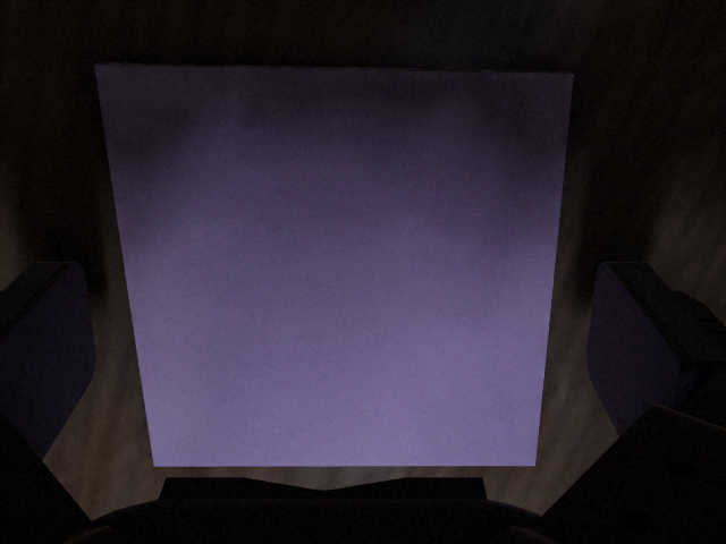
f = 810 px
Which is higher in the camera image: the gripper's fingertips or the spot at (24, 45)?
the spot at (24, 45)
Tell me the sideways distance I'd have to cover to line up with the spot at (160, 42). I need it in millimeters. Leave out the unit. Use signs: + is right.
-30
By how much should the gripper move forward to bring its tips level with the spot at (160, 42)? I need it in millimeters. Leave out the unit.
8
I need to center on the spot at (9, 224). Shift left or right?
left
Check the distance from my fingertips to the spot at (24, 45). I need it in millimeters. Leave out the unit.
68
